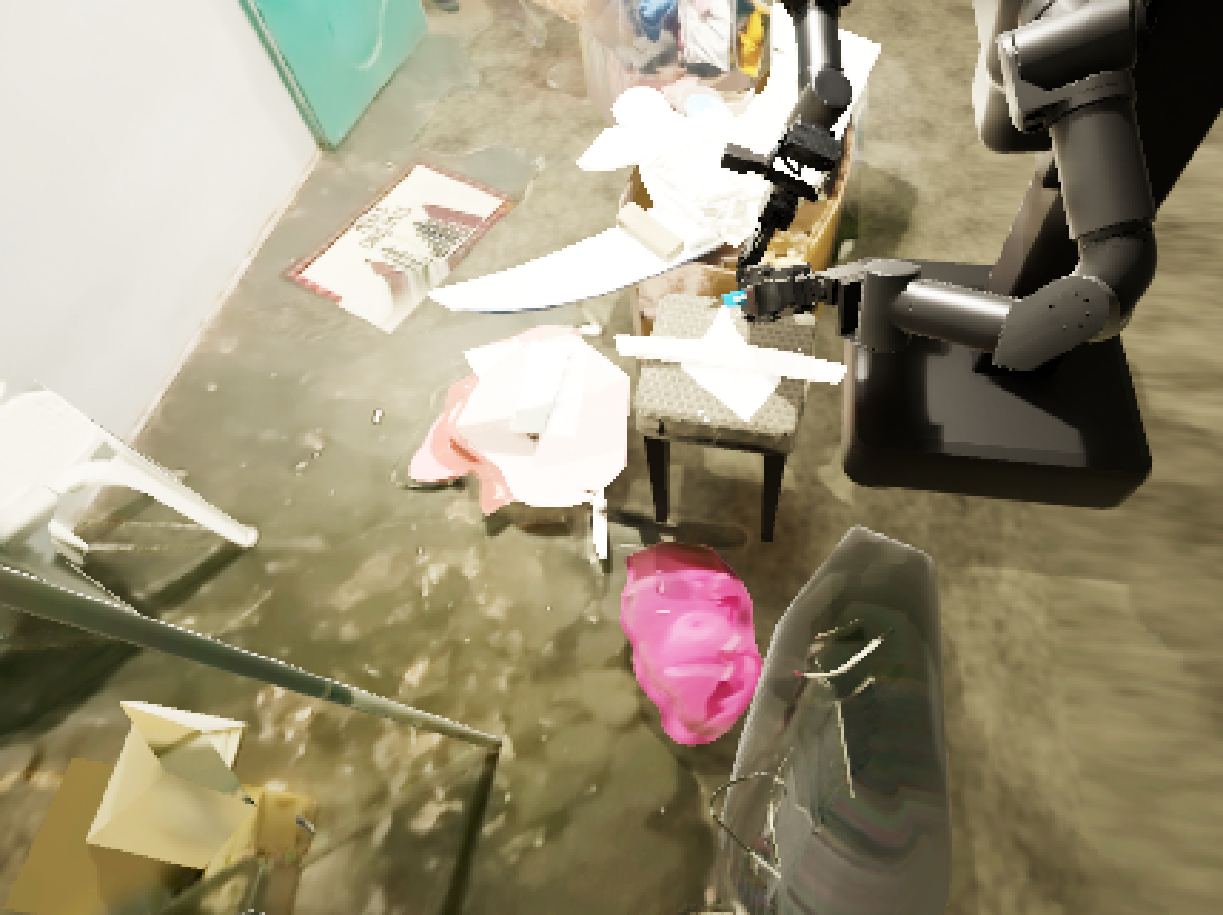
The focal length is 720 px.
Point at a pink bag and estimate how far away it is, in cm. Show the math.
Position in the image: (699, 659)
Opposite edges: (667, 541), (718, 735)
Size in the image = sqrt((718 - 667)**2 + (735 - 541)**2) = 201 px
True size ~ 40.5 cm
Distance = focal length * true size / size in the image = 720 * 40.5 / 201 = 145.1 cm
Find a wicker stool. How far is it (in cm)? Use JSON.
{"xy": [679, 406], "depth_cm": 130.5}
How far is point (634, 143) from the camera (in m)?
1.665
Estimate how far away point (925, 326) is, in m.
0.962
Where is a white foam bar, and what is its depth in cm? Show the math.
Position in the image: (739, 357)
Opposite edges: (616, 341), (846, 371)
Size in the image = sqrt((846 - 616)**2 + (371 - 341)**2) = 232 px
True size ~ 43.0 cm
Distance = focal length * true size / size in the image = 720 * 43.0 / 232 = 133.4 cm
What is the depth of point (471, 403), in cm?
179.1
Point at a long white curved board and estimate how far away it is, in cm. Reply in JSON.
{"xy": [537, 286], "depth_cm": 148.8}
